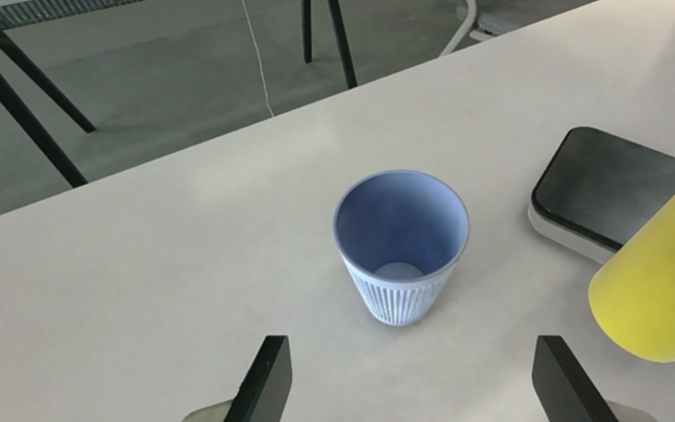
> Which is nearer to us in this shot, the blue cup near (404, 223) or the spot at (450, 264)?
spot at (450, 264)
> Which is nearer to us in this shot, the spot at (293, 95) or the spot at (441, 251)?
spot at (441, 251)
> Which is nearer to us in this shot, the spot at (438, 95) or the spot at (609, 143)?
spot at (609, 143)
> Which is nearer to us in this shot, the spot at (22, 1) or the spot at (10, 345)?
spot at (10, 345)
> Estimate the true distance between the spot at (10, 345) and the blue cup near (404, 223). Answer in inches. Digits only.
12.4
